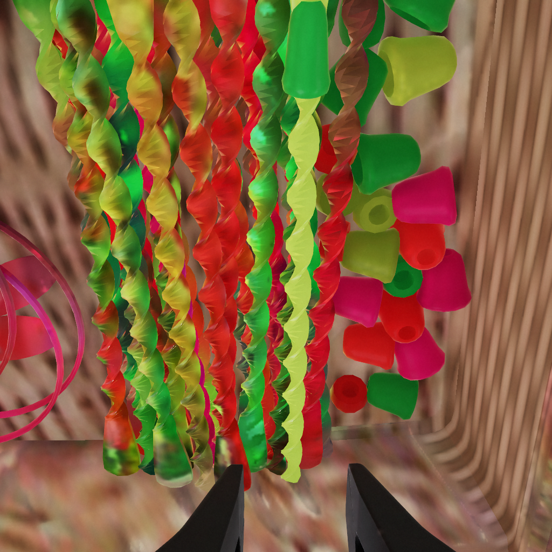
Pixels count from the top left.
Depth-wise, of the yellow green spiral stick at (297,80) and the point at (537,469), the nearer is the yellow green spiral stick at (297,80).
The z-distance from the camera to the twisted stick at (204,203) is 0.200 m.
Out of the point at (511,504) and the point at (2,385), the one further from the camera is the point at (2,385).
The z-distance from the camera to the point at (302,393) is 0.251 m.
Along the camera's viewing axis, the point at (222,409) is 0.256 m out.
The distance from the point at (86,378) to the yellow green spiral stick at (297,80) is 0.196 m.
distance from the twisted stick at (204,203) to the point at (511,504) is roughly 0.184 m
The z-distance from the camera to the point at (86,378) is 0.299 m.
